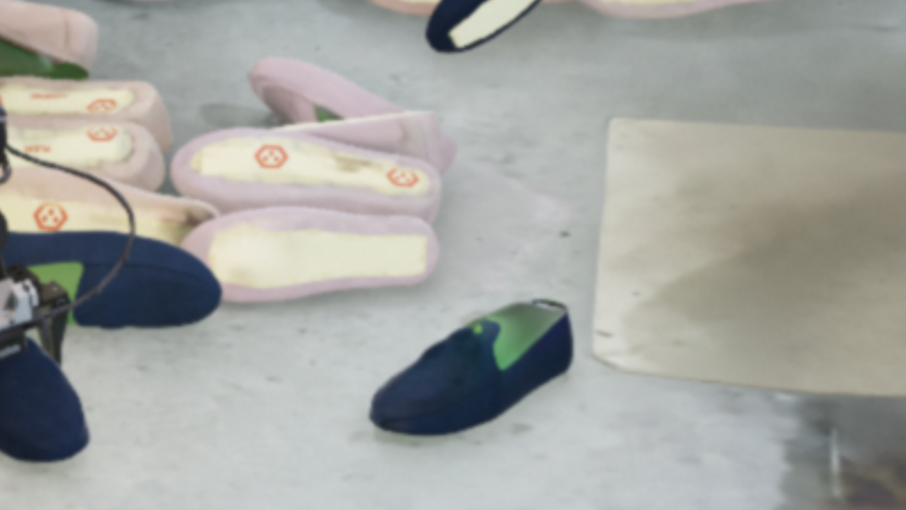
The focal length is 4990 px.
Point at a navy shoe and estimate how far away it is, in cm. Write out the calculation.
Pixel: (467, 359)
Edge pixels: (449, 333), (501, 414)
Size in pixels = sqrt((501 - 449)^2 + (414 - 333)^2) = 96 px
True size: about 8.7 cm
Distance = focal length * true size / size in pixels = 4990 * 8.7 / 96 = 452.2 cm
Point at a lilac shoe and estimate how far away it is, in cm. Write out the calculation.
Pixel: (383, 250)
Edge pixels: (309, 208), (309, 294)
Size in pixels = 294 - 208 = 86 px
True size: about 8.1 cm
Distance = focal length * true size / size in pixels = 4990 * 8.1 / 86 = 470.0 cm
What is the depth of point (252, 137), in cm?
474.4
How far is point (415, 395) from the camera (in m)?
4.461
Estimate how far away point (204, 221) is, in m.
4.681
